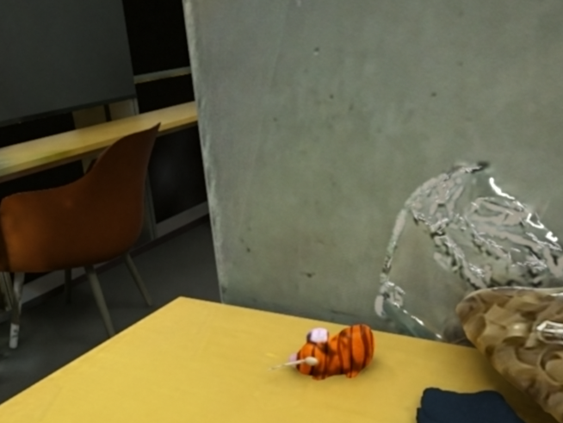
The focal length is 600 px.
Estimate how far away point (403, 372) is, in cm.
52.1
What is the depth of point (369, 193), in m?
0.56
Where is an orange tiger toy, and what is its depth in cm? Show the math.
Pixel: (351, 344)
Edges: (319, 328), (323, 379)
Size in the image = √((323 − 319)² + (379 − 328)²) = 51 px
Real size ≈ 4.6 cm
Distance from the camera = focal length × real size ÷ size in the image = 600 × 4.6 ÷ 51 = 54.1 cm
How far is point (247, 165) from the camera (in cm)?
62.6
